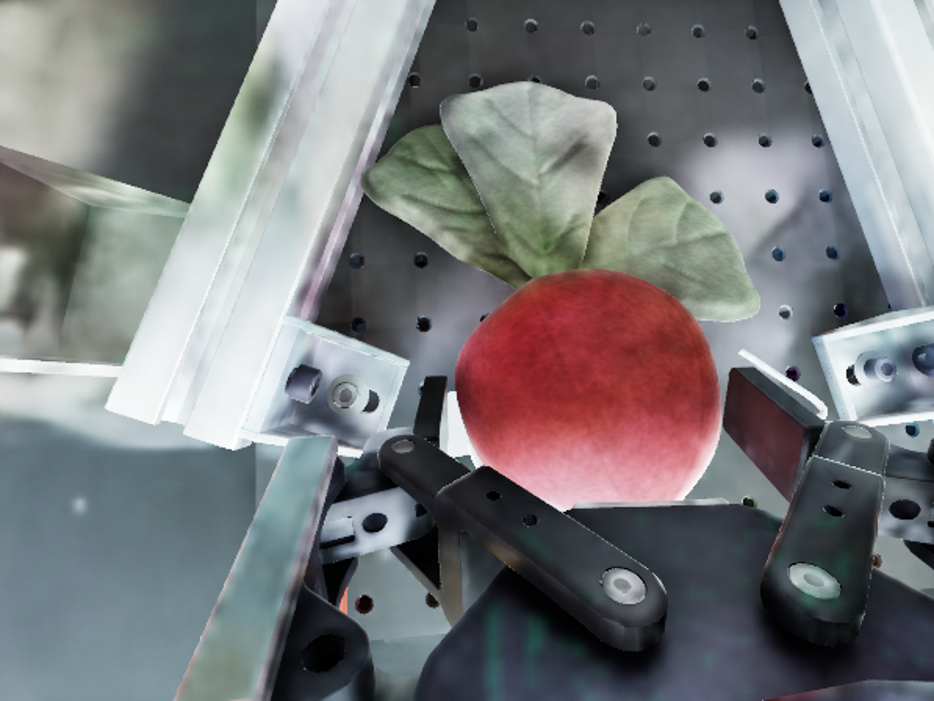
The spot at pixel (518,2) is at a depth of 21.7 centimetres.
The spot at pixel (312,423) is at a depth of 18.3 centimetres.
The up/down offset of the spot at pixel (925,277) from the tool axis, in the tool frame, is 2.5 centimetres up.
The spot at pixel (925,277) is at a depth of 20.7 centimetres.
